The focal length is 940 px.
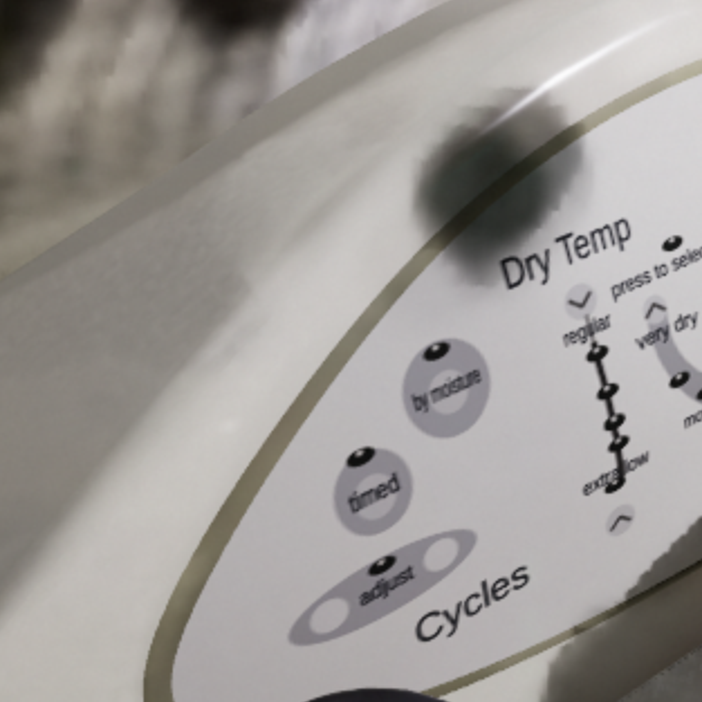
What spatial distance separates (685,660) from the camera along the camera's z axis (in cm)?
27.3

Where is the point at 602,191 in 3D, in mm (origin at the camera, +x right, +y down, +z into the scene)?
(61, -38, 218)

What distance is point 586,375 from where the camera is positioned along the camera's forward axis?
0.225 m

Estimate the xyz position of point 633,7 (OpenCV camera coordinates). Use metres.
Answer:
(0.070, -0.085, 0.217)

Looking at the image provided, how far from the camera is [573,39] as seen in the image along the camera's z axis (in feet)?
0.697

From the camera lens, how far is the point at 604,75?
0.214m

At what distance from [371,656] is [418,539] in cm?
2.9

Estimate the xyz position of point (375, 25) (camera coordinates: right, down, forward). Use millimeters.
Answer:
(13, -178, 496)

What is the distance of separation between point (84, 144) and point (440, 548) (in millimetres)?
316

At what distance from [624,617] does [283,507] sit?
4.41 inches

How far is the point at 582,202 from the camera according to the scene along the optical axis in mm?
217

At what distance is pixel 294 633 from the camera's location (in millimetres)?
210

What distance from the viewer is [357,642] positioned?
0.717 feet

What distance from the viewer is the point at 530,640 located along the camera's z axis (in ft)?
0.803

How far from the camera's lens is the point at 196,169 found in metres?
0.237
